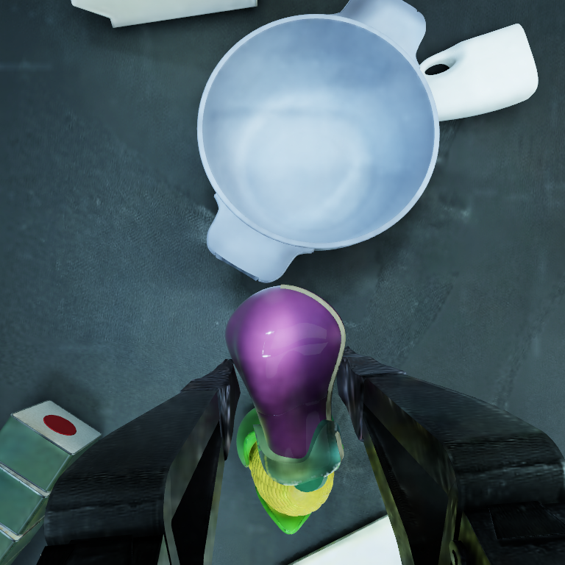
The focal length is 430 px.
distance from camera to the spot at column 356, row 21, in centimeters?
=> 20.9 cm
What distance separates the white bottle @ column 494, row 81 from the camera, in centimeters?
=> 24.2 cm
Say the depth of the purple eggplant @ column 294, row 342. Report lengths in centimeters.
=> 12.9 cm
how far away is the pot @ column 328, row 114 from the camera in this shot
Report lengths in centimeters.
=> 26.0 cm
